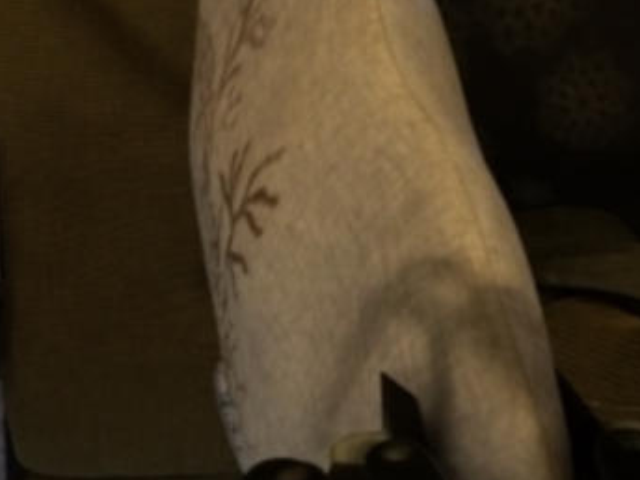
Operator: What distance separates point <194, 369> from point <330, 440>?
[a] 62.8 cm [b] 31.0 cm [c] 15.3 cm [d] 127.0 cm
Robot: [a] 62.8 cm
Operator: Which is farther from the spot the photo was taken from, point <609, 473> or point <330, 440>?
[a] point <330, 440> [b] point <609, 473>
Robot: [a] point <330, 440>
Operator: What's the distance to point <291, 248> from the camera position?
[a] 38.1 cm [b] 120.5 cm [c] 67.8 cm [d] 21.5 cm
Robot: [d] 21.5 cm
Operator: I want to know how far point <399, 173> is from the camera.
[a] 30.2 cm [b] 18.0 cm
Robot: [b] 18.0 cm
Operator: how about point <160, 51>, is it farther than 34 cm from the camera
[a] Yes [b] No
Robot: [a] Yes
Operator: what is distance between point <291, 248> and point <160, 51>
[a] 61.1 cm [b] 31.4 cm [c] 119.2 cm [d] 232.2 cm
Robot: [a] 61.1 cm
Operator: Please report the distance between the lens and point <60, 395>.
[a] 791.4 cm [b] 77.0 cm [c] 364.0 cm [d] 167.4 cm
Robot: [b] 77.0 cm
Operator: What distance is point <194, 369> from the camera at?
[a] 169.0 cm [b] 359.1 cm [c] 37.4 cm [d] 79.5 cm
Robot: [d] 79.5 cm
